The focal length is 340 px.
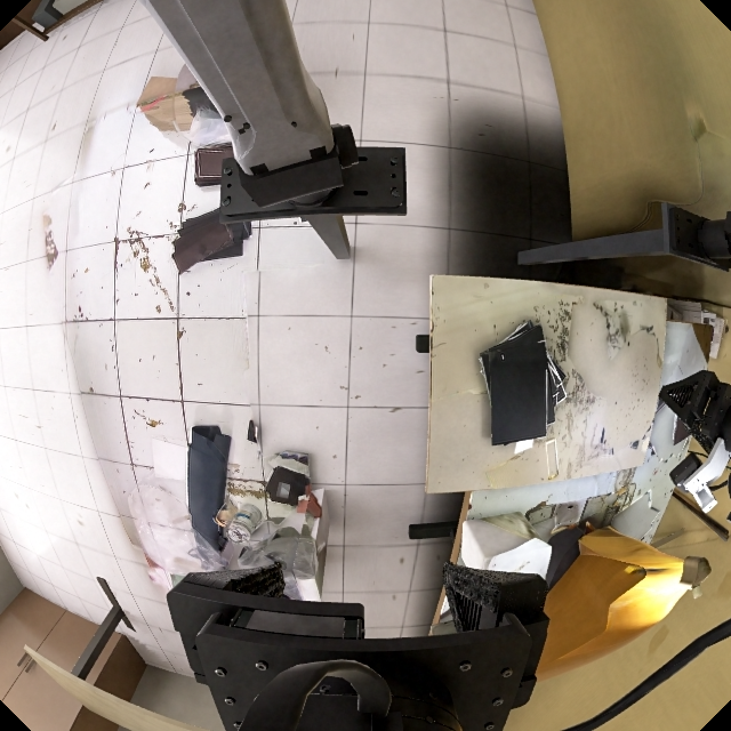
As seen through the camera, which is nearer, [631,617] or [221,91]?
[221,91]

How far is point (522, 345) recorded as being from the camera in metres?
0.36

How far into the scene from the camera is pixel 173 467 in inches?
46.37

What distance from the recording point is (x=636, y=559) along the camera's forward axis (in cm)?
27.6

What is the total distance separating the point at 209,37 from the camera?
0.07m

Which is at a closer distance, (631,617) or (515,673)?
(515,673)

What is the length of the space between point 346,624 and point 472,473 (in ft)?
1.17

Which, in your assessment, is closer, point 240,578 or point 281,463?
point 240,578

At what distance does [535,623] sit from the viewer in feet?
0.29

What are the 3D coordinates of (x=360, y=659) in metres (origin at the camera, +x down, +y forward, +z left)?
(0.082, 0.070, 0.001)

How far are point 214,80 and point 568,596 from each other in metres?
0.64

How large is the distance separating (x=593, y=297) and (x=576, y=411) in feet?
0.50

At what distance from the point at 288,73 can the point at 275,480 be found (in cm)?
124.0

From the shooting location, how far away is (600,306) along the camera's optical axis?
1.203 feet

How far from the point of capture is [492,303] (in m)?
0.36

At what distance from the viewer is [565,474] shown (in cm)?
41.1

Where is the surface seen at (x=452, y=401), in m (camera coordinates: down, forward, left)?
(0.042, 0.387, -0.102)
